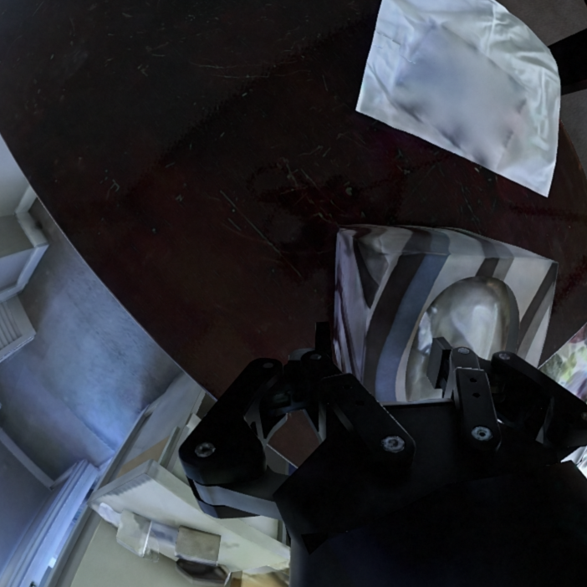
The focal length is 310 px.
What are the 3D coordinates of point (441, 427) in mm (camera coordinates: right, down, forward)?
(43, 38, 76)

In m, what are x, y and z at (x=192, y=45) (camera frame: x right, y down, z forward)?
(-0.091, -0.222, 0.203)

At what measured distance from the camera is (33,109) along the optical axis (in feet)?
0.69

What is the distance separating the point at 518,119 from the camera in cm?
20.8

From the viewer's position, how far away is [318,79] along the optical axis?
21.3 centimetres

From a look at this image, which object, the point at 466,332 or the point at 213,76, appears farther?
the point at 213,76

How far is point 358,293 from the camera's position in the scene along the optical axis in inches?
6.03

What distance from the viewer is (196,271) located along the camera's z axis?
0.26 meters

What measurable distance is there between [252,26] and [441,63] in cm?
16.7

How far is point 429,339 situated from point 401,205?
5.74 inches

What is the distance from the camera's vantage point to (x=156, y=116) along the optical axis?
0.732ft

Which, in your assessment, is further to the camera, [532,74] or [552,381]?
[532,74]

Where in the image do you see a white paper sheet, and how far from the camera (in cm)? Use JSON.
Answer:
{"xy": [431, 91], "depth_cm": 21.0}

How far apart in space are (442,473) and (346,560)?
40mm

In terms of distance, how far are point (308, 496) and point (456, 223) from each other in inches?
10.16

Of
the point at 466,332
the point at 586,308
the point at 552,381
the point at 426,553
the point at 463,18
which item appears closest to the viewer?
the point at 426,553

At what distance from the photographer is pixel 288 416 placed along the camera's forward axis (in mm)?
307

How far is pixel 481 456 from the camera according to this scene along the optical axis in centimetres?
6.0
